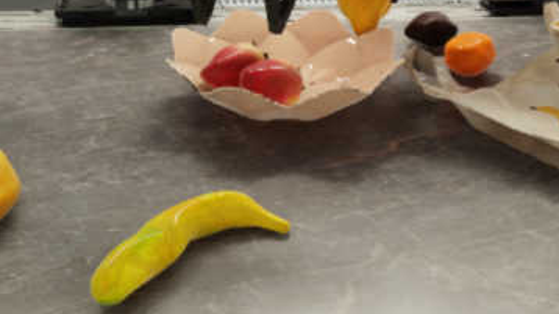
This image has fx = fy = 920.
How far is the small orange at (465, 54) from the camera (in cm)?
107.0
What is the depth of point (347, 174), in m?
0.857
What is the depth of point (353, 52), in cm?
102.8
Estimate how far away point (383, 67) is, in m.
0.973
